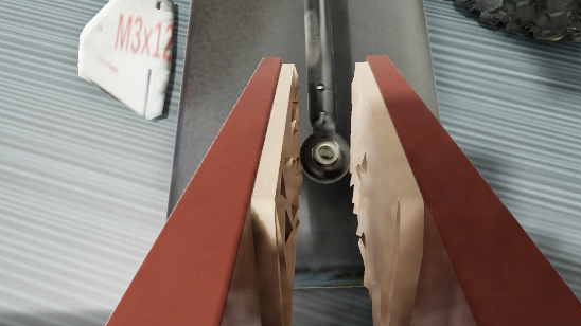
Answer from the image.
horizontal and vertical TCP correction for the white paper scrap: left by 6.2 centimeters, then up by 0.0 centimeters
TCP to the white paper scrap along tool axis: 6.8 centimeters
